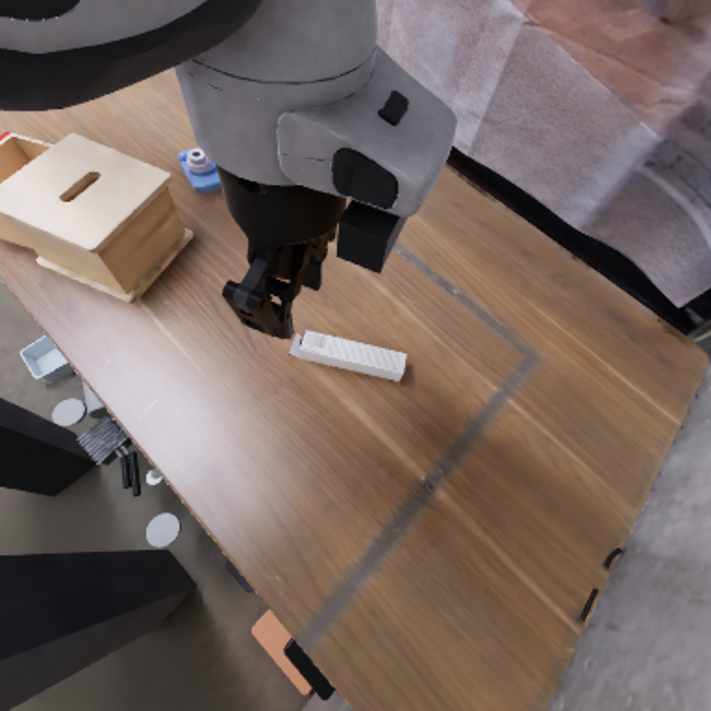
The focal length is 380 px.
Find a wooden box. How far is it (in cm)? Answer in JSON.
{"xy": [110, 256], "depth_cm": 46.3}
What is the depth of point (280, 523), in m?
0.430
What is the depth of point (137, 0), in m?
0.086
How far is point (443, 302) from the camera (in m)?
0.606
